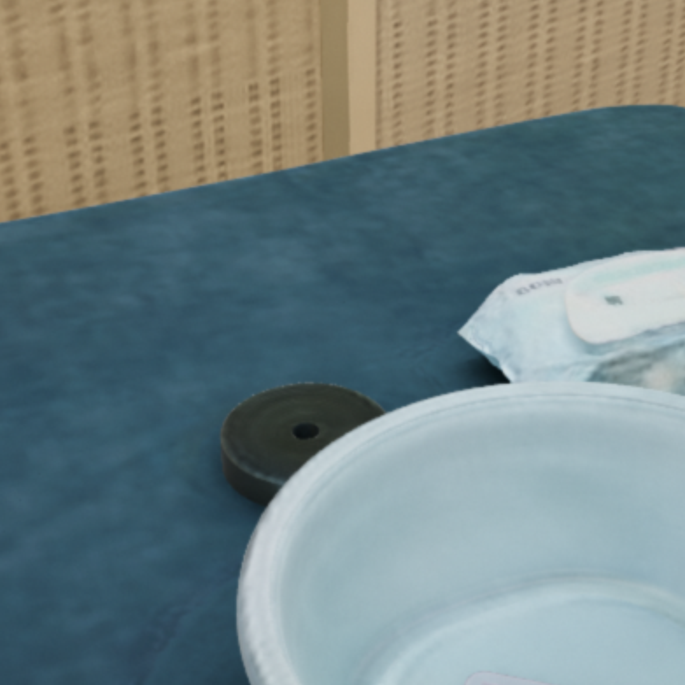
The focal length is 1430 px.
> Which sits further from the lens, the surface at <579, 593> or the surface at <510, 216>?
surface at <510, 216>
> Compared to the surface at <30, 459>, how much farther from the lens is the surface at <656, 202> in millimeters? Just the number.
234
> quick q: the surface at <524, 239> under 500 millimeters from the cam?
no
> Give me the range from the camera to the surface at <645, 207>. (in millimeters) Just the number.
959
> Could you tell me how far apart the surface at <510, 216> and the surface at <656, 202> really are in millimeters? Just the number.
102
